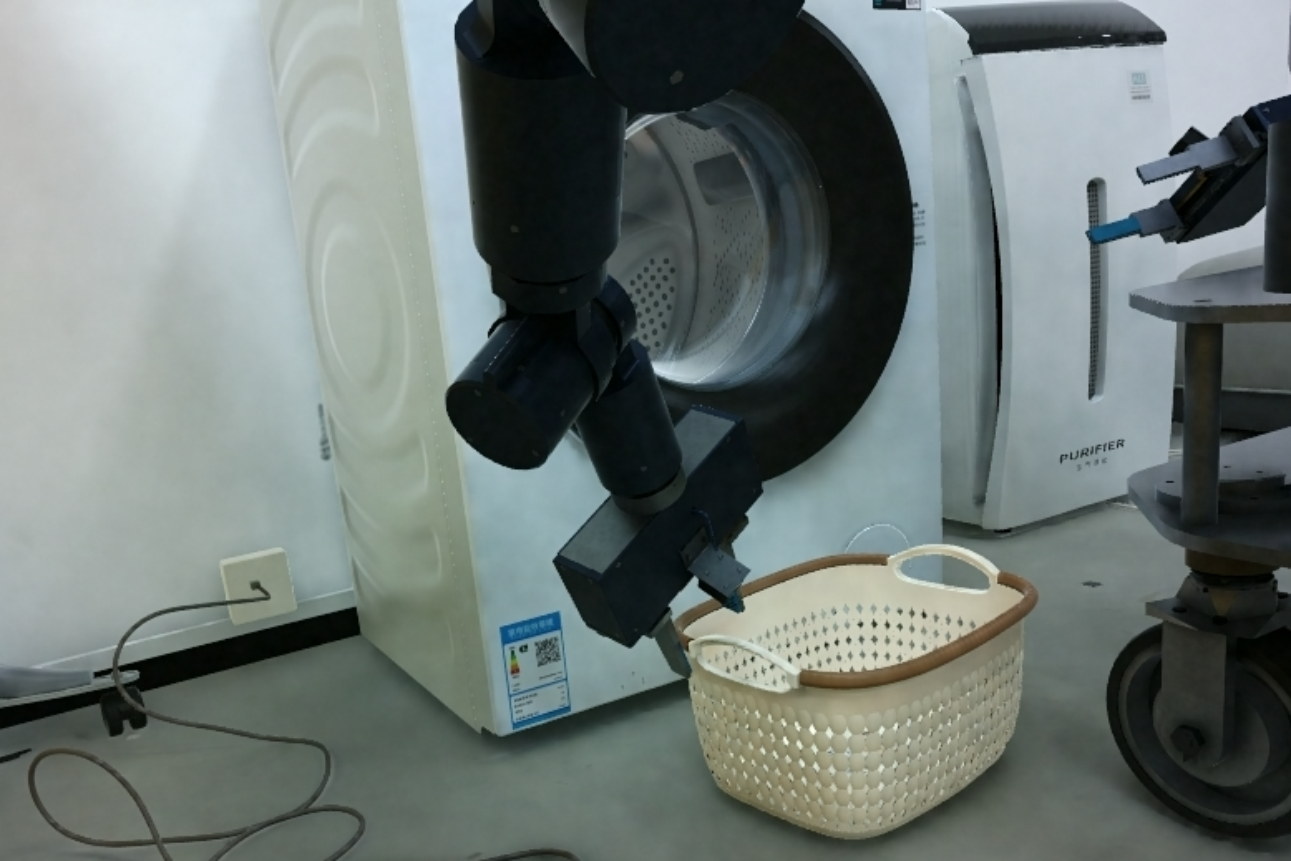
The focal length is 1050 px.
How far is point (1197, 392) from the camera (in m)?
0.66
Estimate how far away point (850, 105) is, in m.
1.06
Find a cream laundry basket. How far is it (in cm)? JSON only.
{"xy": [820, 739], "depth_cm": 79.8}
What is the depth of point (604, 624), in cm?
71.0
